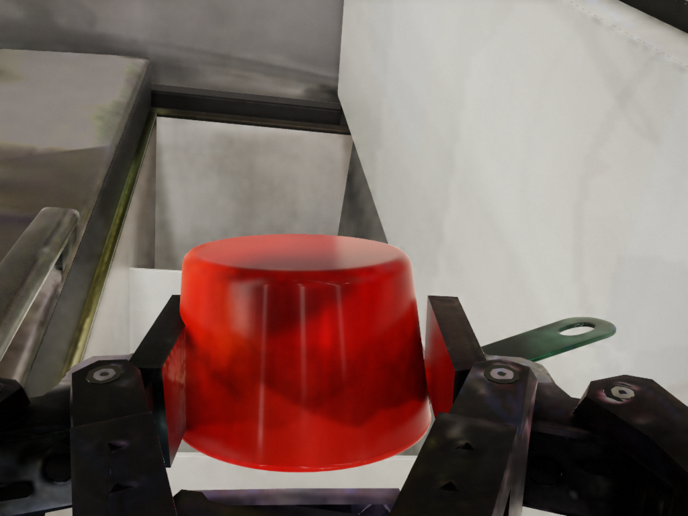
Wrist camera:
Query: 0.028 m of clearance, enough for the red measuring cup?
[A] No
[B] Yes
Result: A
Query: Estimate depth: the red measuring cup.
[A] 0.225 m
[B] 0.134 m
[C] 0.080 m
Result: B
